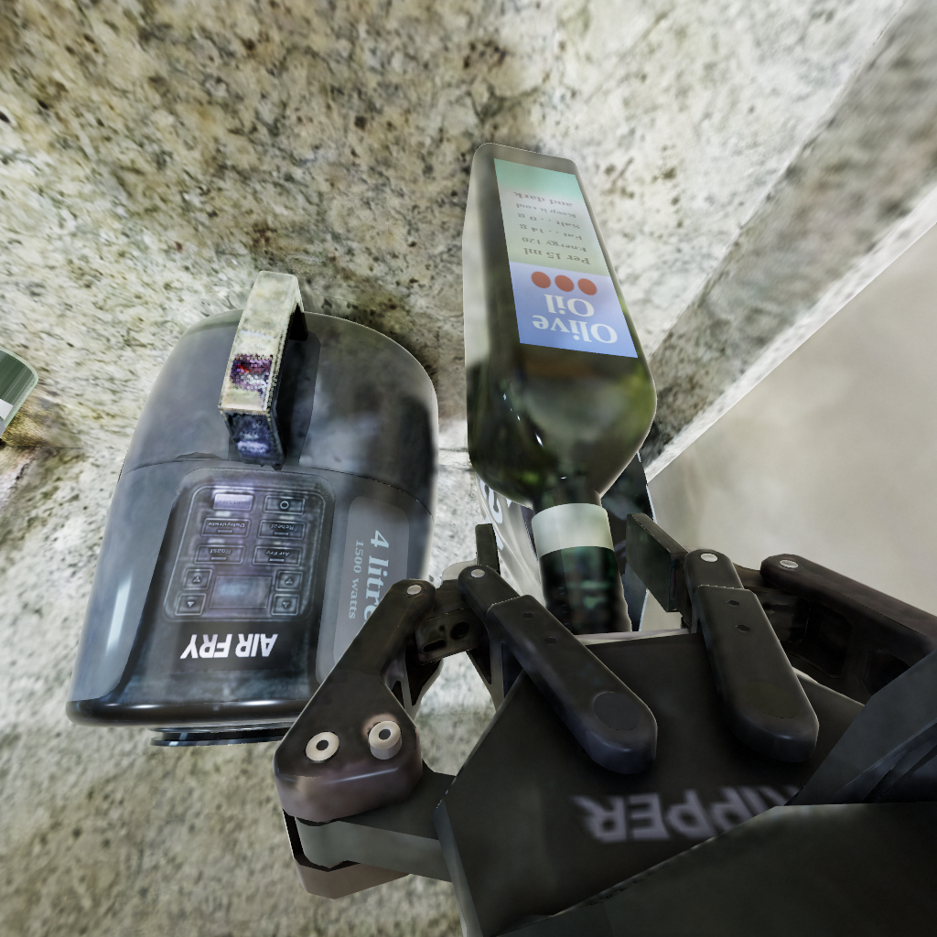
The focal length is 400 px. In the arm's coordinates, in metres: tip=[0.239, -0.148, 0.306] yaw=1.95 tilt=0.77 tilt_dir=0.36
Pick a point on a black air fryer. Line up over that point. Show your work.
Black air fryer: at (291, 509)
Spot straight below the gripper: (506, 208)
Error right in the picture ≈ -0.161 m
Error up in the picture ≈ -0.082 m
Picture right, in the arm's axes = (cos(yaw), sin(yaw)) = (cos(1.95), sin(1.95)) = (-0.370, 0.929)
Picture up, in the arm's axes = (-sin(yaw), cos(yaw)) = (-0.929, -0.370)
Move = error right * picture right + error up * picture up = -0.161 * (-0.370, 0.929) + (-0.082) * (-0.929, -0.370) = (0.136, -0.119) m
Target = tip + move = (0.239, -0.148) + (0.136, -0.119) = (0.375, -0.267) m
Distance to move = sqrt(0.136^2 + (-0.119)^2) = 0.181 m
Lined up already (within 0.02 m)? 0.181 >= 0.02, so no
